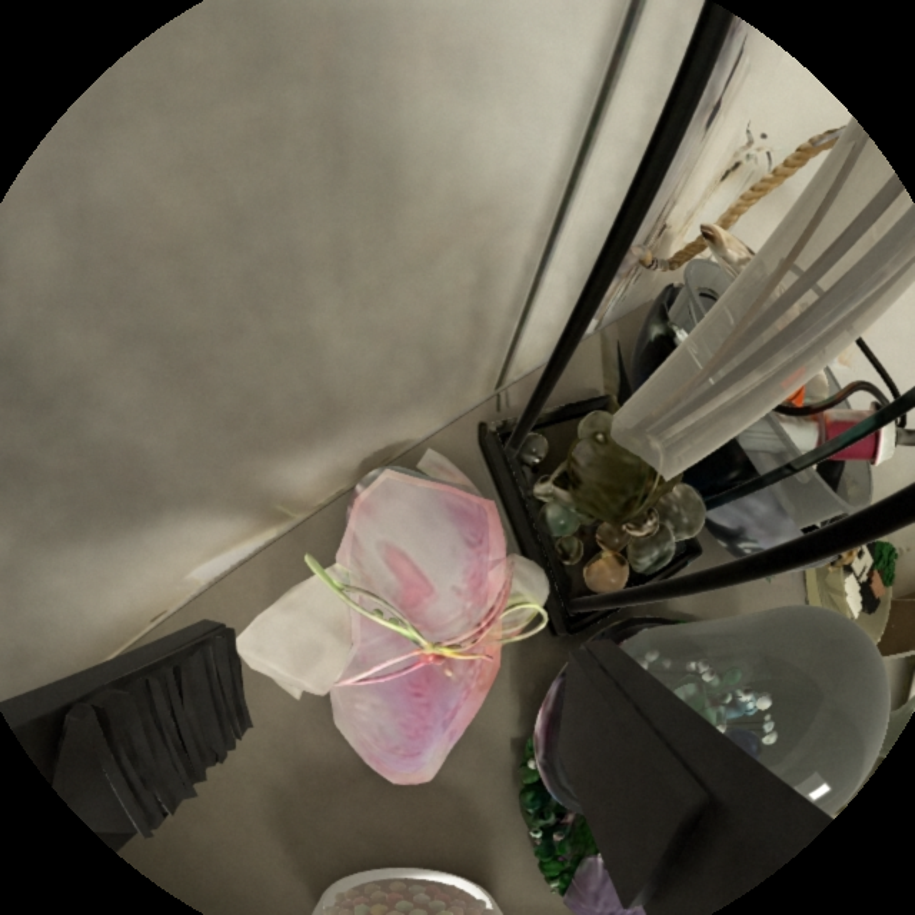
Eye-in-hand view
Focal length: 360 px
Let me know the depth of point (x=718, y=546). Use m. 0.170
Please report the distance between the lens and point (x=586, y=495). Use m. 0.124
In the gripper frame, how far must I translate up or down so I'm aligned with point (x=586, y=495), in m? 0.044 up
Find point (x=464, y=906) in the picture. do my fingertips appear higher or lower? higher
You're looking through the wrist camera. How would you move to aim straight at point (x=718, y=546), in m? 0.168 to the right, 0.009 up
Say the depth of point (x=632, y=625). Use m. 0.121
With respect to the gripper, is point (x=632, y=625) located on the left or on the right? right
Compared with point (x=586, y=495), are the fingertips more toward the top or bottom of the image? bottom
